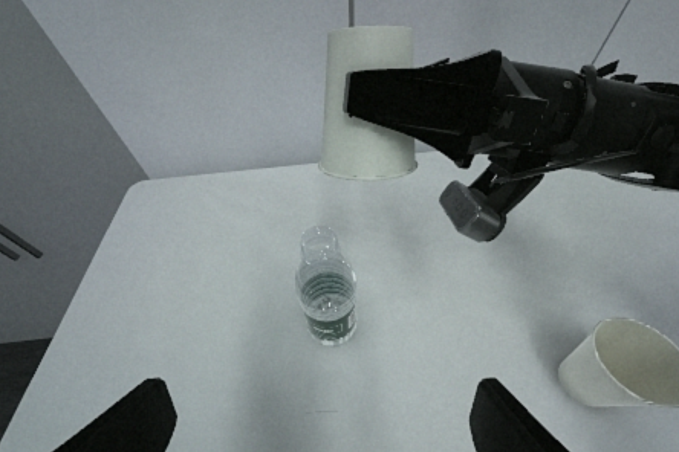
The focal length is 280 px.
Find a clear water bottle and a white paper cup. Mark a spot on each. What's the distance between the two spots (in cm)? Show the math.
Clear water bottle: at (323, 257), depth ~ 22.1 cm
White paper cup: at (661, 379), depth ~ 26.0 cm
Difference in the image plane ~ 32.5 cm
Depth difference = 26.0 - 22.1 = 3.9 cm
Distance = sqrt(difference in the image plane**2 + depth difference**2) = sqrt(32.5**2 + 3.9**2) = 32.7 cm
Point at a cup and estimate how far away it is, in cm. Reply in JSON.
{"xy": [375, 150], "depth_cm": 18.3}
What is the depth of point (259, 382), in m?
0.32
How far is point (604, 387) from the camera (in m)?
0.25
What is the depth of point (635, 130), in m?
0.18
